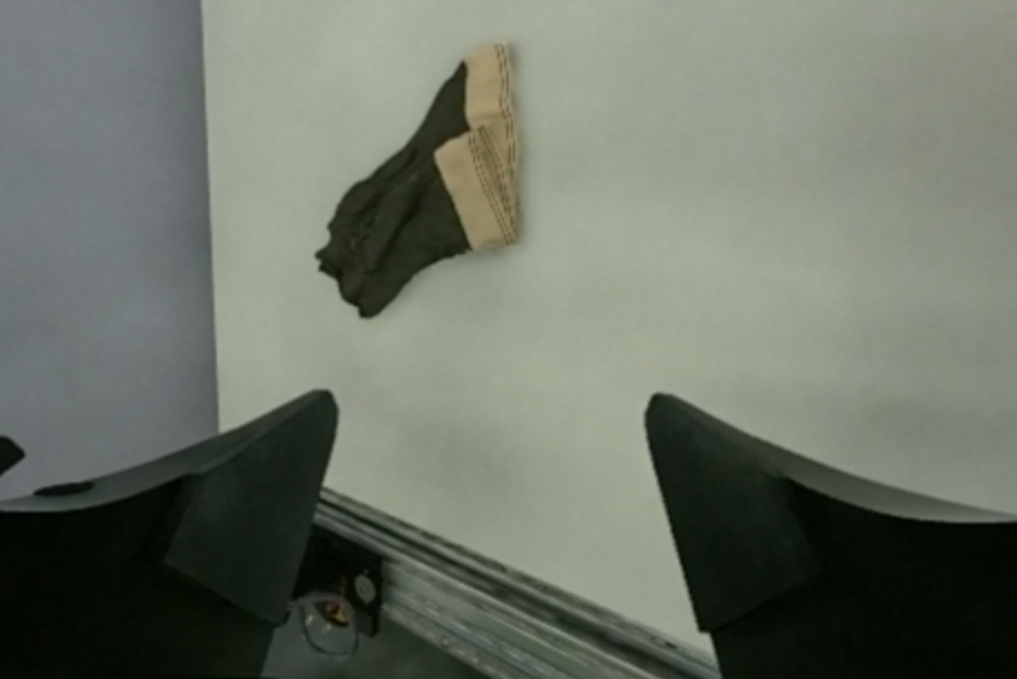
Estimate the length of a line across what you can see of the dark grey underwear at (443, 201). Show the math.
True size ≈ 25.1 cm
Edge pixels: (353, 305), (516, 119)
Size in pixels = √((516 − 353)² + (305 − 119)²) = 247 px
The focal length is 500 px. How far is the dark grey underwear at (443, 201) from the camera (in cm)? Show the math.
Distance = focal length × true size ÷ size in pixels = 500 × 25.1 ÷ 247 = 50.8 cm
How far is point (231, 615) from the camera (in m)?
0.099
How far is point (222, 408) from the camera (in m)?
0.735
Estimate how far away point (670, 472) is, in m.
0.128
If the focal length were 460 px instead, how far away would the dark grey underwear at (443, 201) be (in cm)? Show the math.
Distance = focal length × true size ÷ size in pixels = 460 × 25.1 ÷ 247 = 46.7 cm
